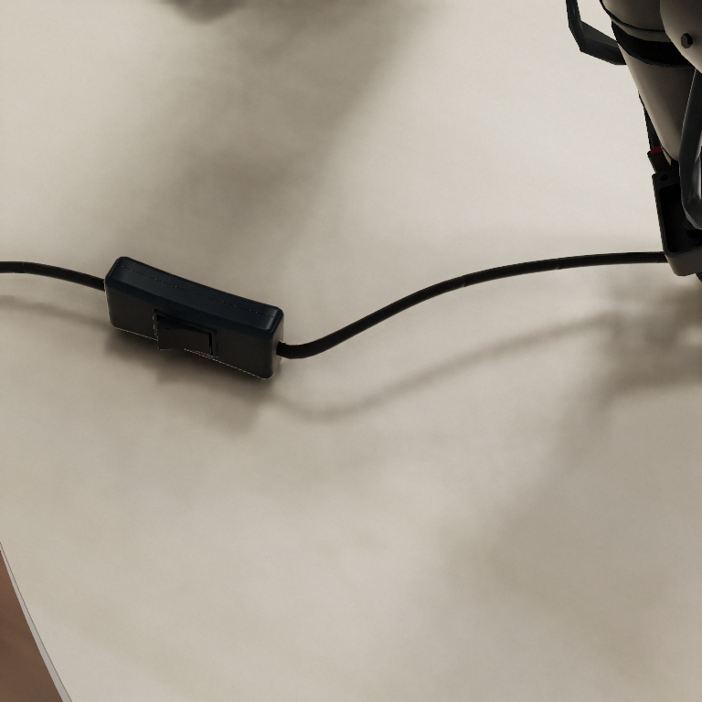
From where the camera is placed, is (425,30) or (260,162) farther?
(425,30)

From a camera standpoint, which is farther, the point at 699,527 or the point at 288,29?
the point at 288,29

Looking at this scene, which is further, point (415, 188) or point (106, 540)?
point (415, 188)

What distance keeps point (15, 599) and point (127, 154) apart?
0.805m

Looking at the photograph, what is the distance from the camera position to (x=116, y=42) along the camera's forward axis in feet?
1.827

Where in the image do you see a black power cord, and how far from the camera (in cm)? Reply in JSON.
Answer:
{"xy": [56, 273], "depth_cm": 46.3}

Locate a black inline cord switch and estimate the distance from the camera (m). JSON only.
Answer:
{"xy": [206, 315], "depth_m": 0.443}

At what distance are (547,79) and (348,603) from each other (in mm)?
246

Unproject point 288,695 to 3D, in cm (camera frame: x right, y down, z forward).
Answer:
(-1.8, 9.7, 39.2)

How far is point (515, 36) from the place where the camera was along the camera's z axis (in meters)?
0.571

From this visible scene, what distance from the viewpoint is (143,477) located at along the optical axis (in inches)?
17.07

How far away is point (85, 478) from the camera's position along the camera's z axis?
43.2cm

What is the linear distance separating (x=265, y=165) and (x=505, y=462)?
0.499 ft

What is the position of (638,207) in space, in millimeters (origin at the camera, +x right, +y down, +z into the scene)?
(106, -53, 515)

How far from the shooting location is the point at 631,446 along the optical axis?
45.0 centimetres

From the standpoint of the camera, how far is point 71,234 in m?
0.494

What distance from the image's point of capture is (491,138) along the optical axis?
0.534 m

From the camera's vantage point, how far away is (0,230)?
0.493 m

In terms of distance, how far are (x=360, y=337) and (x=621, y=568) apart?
0.382ft
